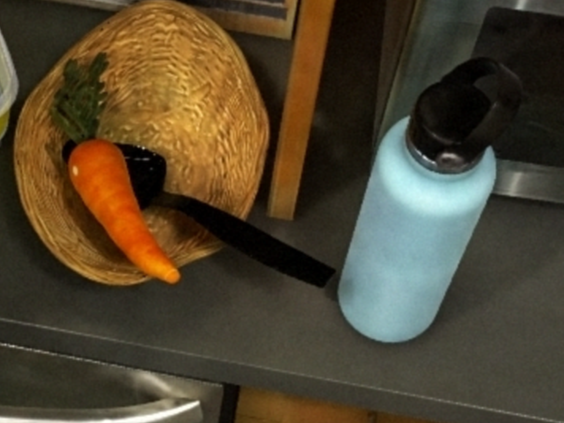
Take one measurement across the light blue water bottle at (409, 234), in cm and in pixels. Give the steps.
True span ≈ 7.0 cm
Edges: (358, 215), (462, 254)
Span in the image = √((462 − 358)² + (254 − 215)²) = 111 px
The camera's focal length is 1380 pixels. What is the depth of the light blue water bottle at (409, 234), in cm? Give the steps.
Depth = focal length × true span / span in the image = 1380 × 7.0 / 111 = 87.0 cm
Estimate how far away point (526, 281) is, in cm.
101.1
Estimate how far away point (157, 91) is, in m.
1.055
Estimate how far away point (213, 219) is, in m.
0.951
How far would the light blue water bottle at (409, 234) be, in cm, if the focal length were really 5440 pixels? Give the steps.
Depth = focal length × true span / span in the image = 5440 × 7.0 / 111 = 343.1 cm
